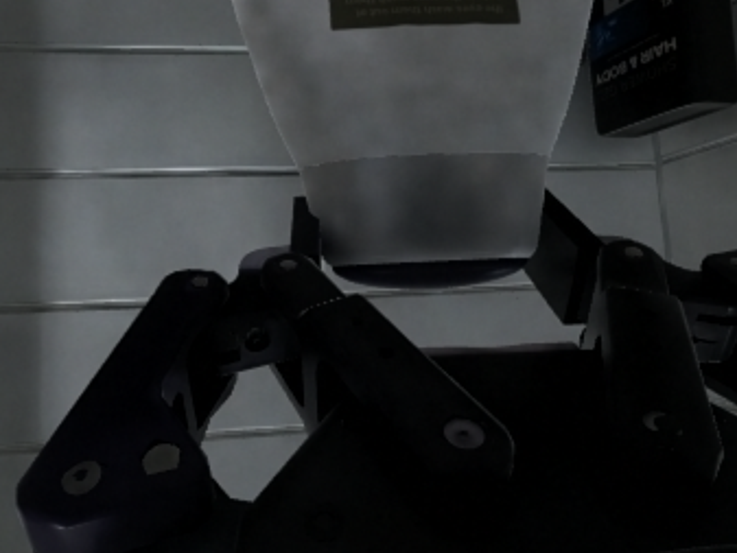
Kindly provide the distance between the large white bottle at 416,38 and the point at 272,427.

About 24.5 cm.

Taking depth into account, what's the distance between the point at 60,492 and the point at 228,451?

About 25.9 cm.

In this photo, does the point at 211,180 lie less than 20 cm from the point the shot was taken from? Write 1 for yes and 0 for no.

0

